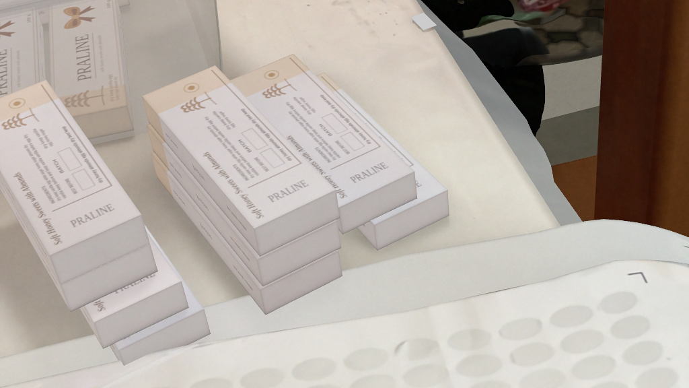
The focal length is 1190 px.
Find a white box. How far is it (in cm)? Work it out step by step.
Position in the image: (56, 203)
Endpoints: (14, 205), (100, 156)
Size in pixels = √((100 − 14)² + (205 − 156)²) = 99 px
Actual size ≈ 5.4 cm
Depth = focal length × actual size ÷ size in pixels = 1190 × 5.4 ÷ 99 = 64.9 cm
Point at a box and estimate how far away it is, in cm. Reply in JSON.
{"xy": [126, 272], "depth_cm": 64.8}
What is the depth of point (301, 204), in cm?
65.7
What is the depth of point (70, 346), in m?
0.681
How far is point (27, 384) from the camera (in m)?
0.653
